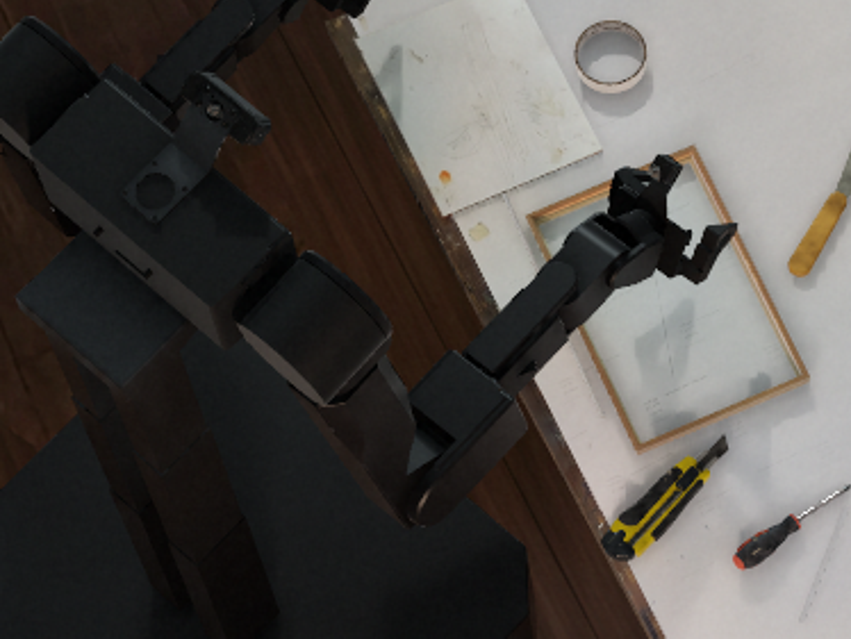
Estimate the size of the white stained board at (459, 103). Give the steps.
True size ≈ 20.3 cm
Edges: (400, 133), (554, 56)
Size in the image = sqrt((554 - 400)^2 + (133 - 56)^2) = 172 px
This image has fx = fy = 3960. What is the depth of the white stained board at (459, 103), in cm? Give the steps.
Distance from the camera = focal length * true size / size in the image = 3960 * 20.3 / 172 = 467.4 cm
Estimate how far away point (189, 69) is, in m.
4.421
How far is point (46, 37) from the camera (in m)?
4.015
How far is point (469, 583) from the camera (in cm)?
486.7
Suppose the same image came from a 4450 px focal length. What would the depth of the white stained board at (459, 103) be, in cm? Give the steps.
Distance from the camera = focal length * true size / size in the image = 4450 * 20.3 / 172 = 525.2 cm
